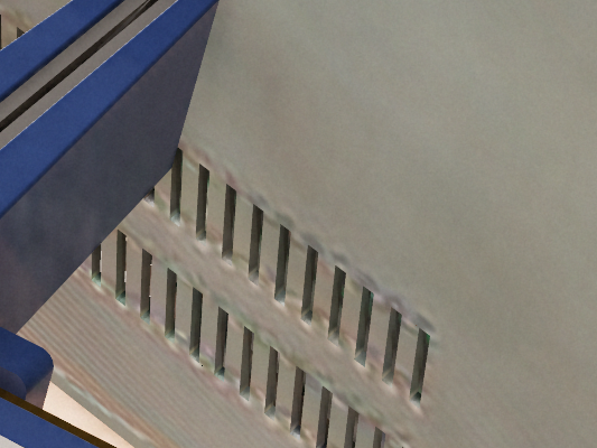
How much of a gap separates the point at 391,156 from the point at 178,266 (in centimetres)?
6.9

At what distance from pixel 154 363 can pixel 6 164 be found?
0.458 feet

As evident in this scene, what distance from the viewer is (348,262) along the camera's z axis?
50.9 centimetres

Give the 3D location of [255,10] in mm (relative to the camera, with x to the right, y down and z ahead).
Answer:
(-5, -27, 484)

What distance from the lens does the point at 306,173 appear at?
50.2 centimetres

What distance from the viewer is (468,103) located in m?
0.463

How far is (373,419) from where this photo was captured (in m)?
0.533

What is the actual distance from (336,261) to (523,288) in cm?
3.8

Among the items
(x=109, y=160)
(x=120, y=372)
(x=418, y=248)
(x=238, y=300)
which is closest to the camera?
(x=109, y=160)

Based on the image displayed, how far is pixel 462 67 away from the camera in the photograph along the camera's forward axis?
1.507 feet

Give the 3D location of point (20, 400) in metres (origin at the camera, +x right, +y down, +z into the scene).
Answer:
(-0.029, 0.018, 0.392)

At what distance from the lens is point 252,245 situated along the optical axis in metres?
0.526

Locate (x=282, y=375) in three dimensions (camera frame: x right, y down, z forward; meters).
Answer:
(-0.002, 0.022, 0.544)

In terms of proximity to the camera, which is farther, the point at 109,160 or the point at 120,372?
the point at 120,372

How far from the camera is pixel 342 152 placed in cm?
49.2

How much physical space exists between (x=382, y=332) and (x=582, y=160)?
0.069 meters

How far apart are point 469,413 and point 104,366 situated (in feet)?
0.289

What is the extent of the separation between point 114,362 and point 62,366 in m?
0.017

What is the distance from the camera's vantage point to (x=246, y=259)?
0.529m

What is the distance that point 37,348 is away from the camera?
1.305 ft

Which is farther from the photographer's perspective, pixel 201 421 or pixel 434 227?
pixel 201 421

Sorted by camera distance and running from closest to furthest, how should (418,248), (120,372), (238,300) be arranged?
1. (418,248)
2. (238,300)
3. (120,372)

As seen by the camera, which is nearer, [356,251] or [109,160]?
[109,160]
